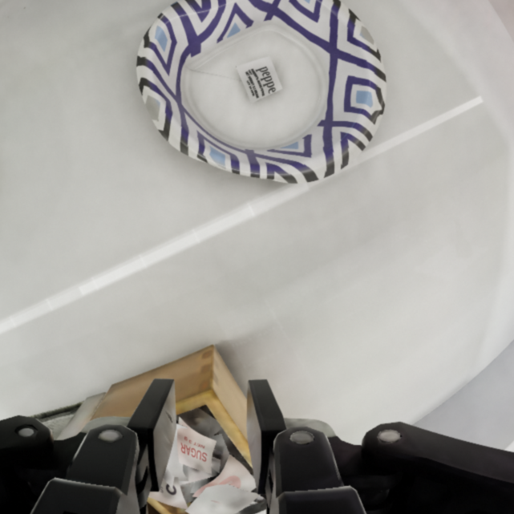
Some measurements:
Input: Shift needed to aim at the white packet at (216, 513), excluding any forward motion?
A: 0.002 metres right; 0.135 metres down
B: 0.002 metres right; 0.135 metres up
Output: A
Input: Wrist camera view: which way, up or down, to aim the gripper at the sugar packet at (188, 439)?
A: down
B: up
Output: A
Input: In the gripper's frame of reference, is the pink packet at (240, 478) up or down from the jaws' axis, and how much?
A: 0.096 metres up
B: 0.096 metres down
Output: B
Input: Would the jaws have to travel up or down in the wrist-cam image to be aimed directly at pixel (238, 264)?
A: up
B: down
Output: A
